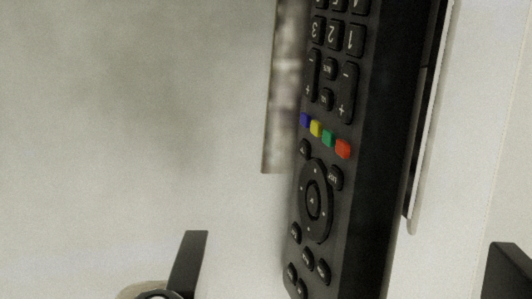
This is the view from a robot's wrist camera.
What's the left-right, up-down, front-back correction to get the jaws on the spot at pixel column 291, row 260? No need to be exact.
Left by 2 centimeters / down by 2 centimeters / forward by 2 centimeters.
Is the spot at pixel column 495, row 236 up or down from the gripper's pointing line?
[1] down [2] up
1
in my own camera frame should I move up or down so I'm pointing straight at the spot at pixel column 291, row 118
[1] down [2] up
2
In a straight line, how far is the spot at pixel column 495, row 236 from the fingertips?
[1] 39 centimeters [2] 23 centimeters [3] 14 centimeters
3
